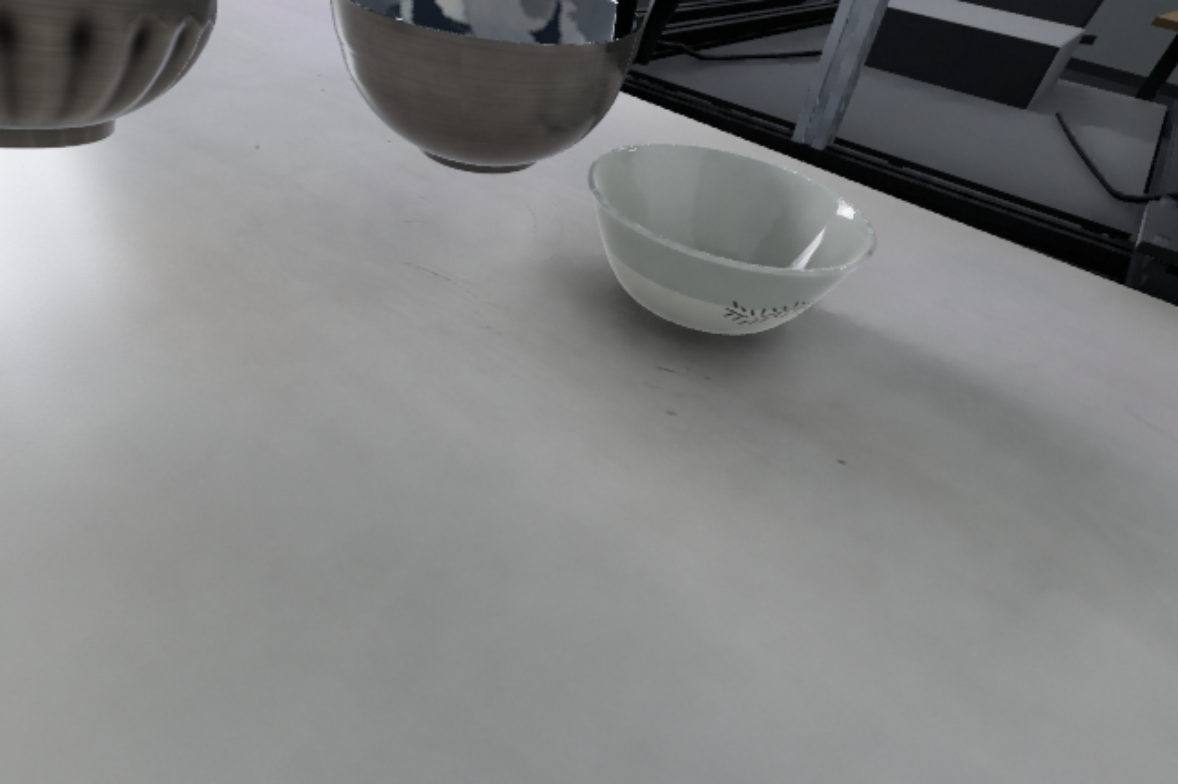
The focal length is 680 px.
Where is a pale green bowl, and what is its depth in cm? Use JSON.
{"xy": [732, 210], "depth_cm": 36.5}
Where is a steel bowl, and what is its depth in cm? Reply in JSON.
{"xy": [444, 42], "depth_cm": 25.9}
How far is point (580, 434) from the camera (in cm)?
25.3
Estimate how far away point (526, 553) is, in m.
0.208
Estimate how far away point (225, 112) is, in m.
0.438
